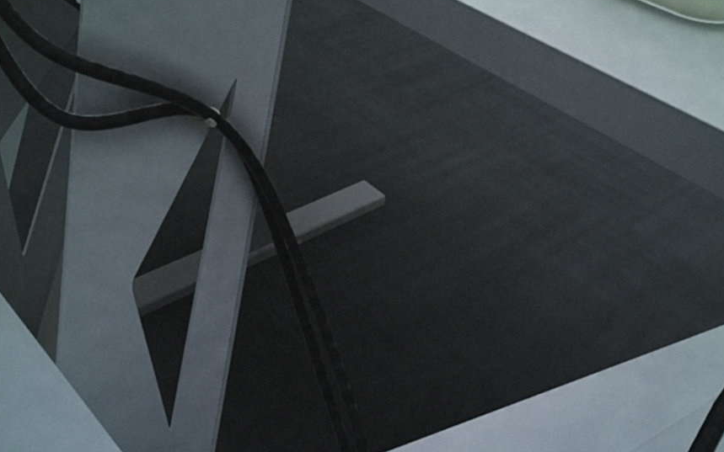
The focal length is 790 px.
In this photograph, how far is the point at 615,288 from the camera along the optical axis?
133.2 cm

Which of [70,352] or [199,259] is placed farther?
[199,259]

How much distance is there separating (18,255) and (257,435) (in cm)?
74.2

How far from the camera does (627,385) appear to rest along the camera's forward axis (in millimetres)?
188

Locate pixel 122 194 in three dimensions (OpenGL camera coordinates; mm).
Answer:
(-74, 10, -246)

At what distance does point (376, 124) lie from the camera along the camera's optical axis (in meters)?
1.705

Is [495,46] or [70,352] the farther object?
[495,46]

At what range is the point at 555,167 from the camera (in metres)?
1.617

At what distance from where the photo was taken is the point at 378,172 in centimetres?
156.2

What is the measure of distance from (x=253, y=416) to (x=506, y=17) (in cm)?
85.1

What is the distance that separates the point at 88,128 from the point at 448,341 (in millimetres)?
1040

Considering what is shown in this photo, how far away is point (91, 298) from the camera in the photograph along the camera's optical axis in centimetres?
25.2

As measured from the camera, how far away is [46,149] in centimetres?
155.8

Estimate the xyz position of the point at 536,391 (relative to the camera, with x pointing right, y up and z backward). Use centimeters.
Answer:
(25.6, -24.4, -114.3)

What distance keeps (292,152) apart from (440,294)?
48.5 cm

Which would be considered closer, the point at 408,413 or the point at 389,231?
the point at 408,413

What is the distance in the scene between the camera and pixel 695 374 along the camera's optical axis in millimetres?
181

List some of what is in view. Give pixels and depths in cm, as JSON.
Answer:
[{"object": "black cable", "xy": [57, 117], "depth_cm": 20.9}]
